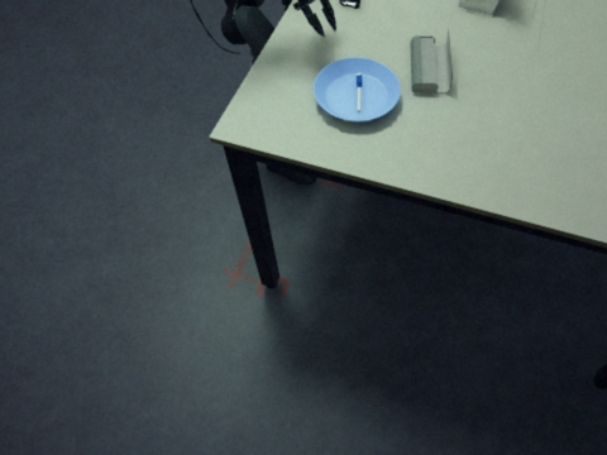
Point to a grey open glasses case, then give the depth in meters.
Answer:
(423, 49), 1.204 meters

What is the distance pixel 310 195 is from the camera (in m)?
1.987

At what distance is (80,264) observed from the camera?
1.887 meters

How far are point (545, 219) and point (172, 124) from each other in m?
1.599

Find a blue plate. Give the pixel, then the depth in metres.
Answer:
(380, 94), 1.172 metres

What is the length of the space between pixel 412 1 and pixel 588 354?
1.185 m

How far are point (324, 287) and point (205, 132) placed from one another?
827mm

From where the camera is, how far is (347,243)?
1877mm

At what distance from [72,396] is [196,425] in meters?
0.393

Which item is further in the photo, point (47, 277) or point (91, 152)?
point (91, 152)

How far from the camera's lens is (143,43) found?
244.2cm

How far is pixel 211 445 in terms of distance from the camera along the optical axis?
5.131ft

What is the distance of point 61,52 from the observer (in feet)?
7.981

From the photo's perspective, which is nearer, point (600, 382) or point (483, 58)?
point (483, 58)

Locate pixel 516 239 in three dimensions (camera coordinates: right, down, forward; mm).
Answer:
(751, 42, 1851)

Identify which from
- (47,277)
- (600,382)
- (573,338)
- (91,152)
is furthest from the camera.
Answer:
(91,152)

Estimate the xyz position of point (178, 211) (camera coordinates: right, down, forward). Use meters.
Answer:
(-0.450, -0.057, 1.978)

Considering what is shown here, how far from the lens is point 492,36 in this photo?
125.7 centimetres

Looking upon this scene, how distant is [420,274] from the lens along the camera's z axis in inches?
70.91
